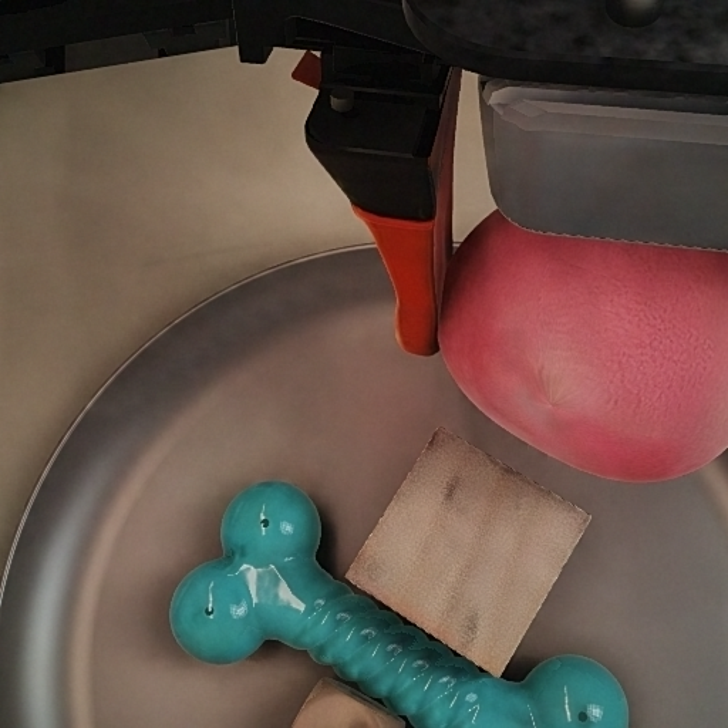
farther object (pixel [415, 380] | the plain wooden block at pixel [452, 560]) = Pixel [415, 380]
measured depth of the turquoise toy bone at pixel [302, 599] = 27.5 centimetres
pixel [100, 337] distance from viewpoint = 33.8 centimetres
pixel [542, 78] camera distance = 9.6 centimetres
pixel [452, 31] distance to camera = 9.6 centimetres
